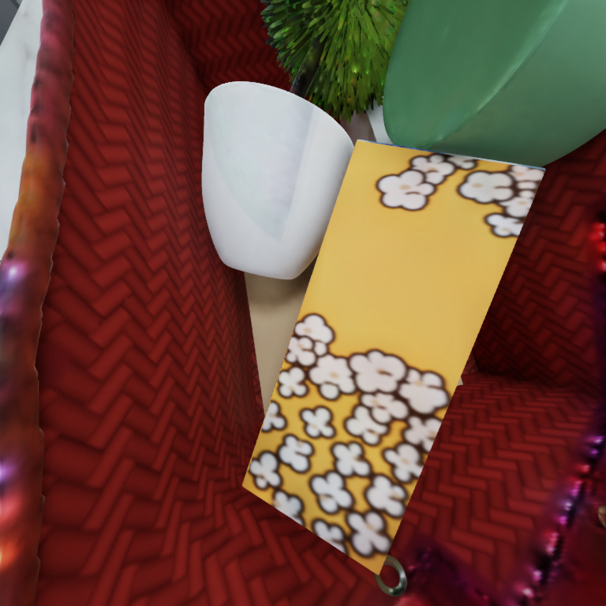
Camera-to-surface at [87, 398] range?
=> 57 millimeters
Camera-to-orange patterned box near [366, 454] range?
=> 73 millimeters
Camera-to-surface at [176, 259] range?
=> 105 millimeters
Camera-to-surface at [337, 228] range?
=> 95 millimeters
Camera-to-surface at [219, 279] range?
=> 150 millimeters
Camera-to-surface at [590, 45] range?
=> 67 millimeters
